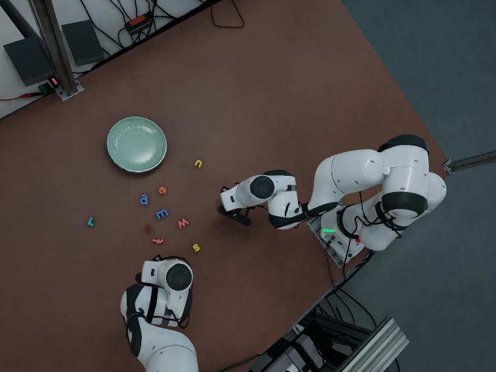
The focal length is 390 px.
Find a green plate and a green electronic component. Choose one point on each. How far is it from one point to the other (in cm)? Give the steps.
Green plate: pixel (133, 148), depth ≈ 138.9 cm
Green electronic component: pixel (49, 85), depth ≈ 135.2 cm
Gap in the image plane ≈ 34.9 cm
Depth gap = 138.9 - 135.2 = 3.7 cm
Distance = sqrt(gap in the image plane^2 + depth gap^2) = sqrt(34.9^2 + 3.7^2) = 35.1 cm
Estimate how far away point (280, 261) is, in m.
1.53
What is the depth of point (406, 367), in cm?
248.0
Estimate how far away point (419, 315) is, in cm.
256.3
